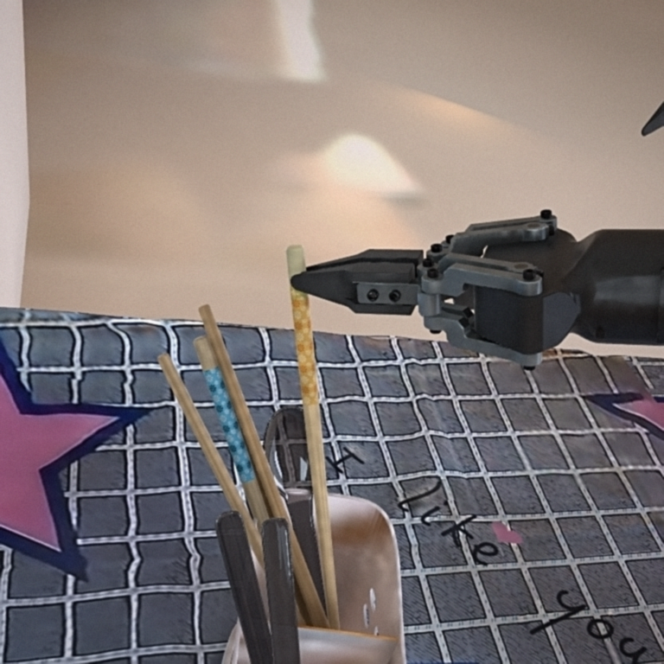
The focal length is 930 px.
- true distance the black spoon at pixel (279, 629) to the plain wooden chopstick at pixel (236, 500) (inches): 2.7
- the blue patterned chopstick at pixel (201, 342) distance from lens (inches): 19.1
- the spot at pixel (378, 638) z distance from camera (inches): 18.7
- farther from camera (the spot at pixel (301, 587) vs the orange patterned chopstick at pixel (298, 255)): spot at pixel (301, 587)
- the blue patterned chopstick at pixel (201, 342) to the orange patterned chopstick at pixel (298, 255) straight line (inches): 3.3
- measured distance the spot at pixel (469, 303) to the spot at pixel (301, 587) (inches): 7.5
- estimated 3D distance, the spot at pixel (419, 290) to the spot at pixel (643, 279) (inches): 3.6
